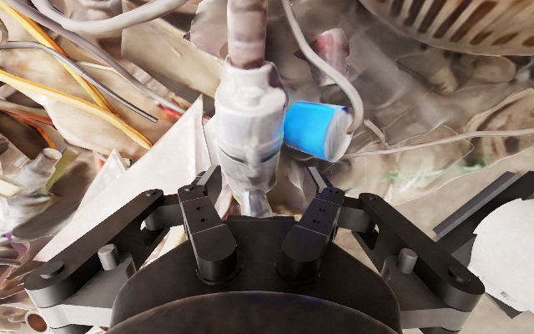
> Fingertips: closer than 0.04 m to the blue capacitor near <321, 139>?
No.
> The yellow-orange cable near <110, 116> — how much sideways and how much up or down to line up? In metres, please. Just the number. Positive means right and down.
[-0.14, -0.04]
> How far away from the fingertips is the thin dark grey cable near <90, 78>? In metres, please. Just the number.
0.17
> How far away along the pointing direction is the yellow-orange cable near <110, 116> from the gripper fingertips? In metres, please. Just the number.
0.04
> Quick one: lateral offset from the jaws to the red-orange cable near <39, 117>? In metres, please. Just the number. Count right as positive.
-0.25
> If the jaws kept going straight ahead, would they pass within 0.03 m of the point at <202, 143>?
No.
> How far forward until the jaws are level with the red-orange cable near <39, 117>? In metres, please. Just the number.
0.08
> How far is the point at <24, 201> displaced sideways from the gripper fingers? In metres, please. Just the number. Positive means right.
-0.28
